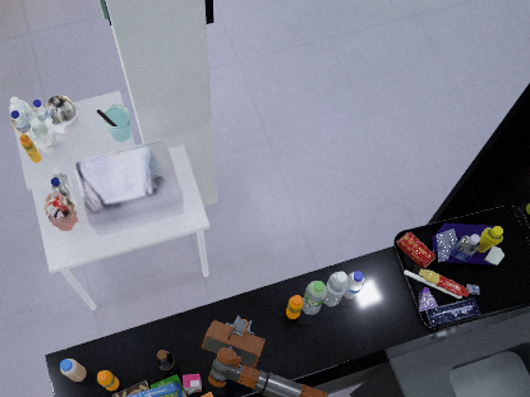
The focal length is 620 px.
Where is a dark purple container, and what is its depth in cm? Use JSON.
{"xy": [462, 229], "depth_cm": 208.5}
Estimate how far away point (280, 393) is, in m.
1.51
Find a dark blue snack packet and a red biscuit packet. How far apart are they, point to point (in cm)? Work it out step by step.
Dark blue snack packet: at (448, 310), depth ≈ 199.6 cm
Red biscuit packet: at (406, 240), depth ≈ 205.4 cm
Difference across the image ≈ 25.6 cm
Depth difference = 205.4 - 199.6 = 5.8 cm
Distance = √(difference across the image² + depth difference²) = √(25.6² + 5.8²) = 26.2 cm
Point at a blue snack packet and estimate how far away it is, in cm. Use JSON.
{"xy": [169, 391], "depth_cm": 186.7}
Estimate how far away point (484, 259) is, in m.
2.04
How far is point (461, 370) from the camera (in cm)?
239.7
